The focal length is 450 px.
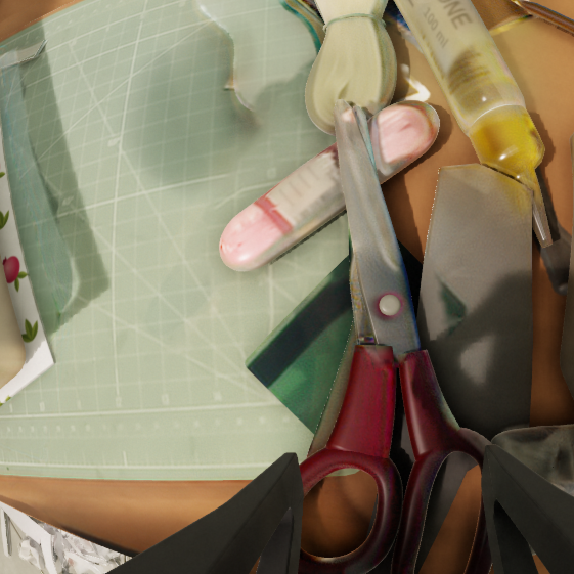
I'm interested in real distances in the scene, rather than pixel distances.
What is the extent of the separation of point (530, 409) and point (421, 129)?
0.125 metres

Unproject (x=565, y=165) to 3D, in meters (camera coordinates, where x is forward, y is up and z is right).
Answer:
(0.174, 0.061, 0.123)

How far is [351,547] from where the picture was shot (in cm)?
16.7

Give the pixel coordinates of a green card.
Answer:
(308, 374)

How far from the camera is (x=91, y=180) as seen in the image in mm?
220

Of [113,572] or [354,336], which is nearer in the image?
[113,572]

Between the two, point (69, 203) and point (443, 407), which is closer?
point (443, 407)

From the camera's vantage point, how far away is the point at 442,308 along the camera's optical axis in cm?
17.0

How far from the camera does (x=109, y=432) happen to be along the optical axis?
19.6cm

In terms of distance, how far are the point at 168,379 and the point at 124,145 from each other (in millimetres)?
120

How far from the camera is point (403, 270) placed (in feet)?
0.552

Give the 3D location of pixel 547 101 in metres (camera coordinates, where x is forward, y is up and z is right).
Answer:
(0.181, 0.095, 0.119)

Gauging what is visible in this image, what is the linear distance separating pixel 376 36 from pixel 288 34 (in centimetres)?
4.8

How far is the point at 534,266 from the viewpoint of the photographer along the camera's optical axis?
0.170 meters

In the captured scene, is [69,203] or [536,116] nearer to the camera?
[536,116]

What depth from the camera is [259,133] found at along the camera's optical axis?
203 millimetres

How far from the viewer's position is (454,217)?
16.9 cm

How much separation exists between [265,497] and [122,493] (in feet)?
0.486

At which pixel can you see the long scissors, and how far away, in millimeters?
(381,351), 165 millimeters
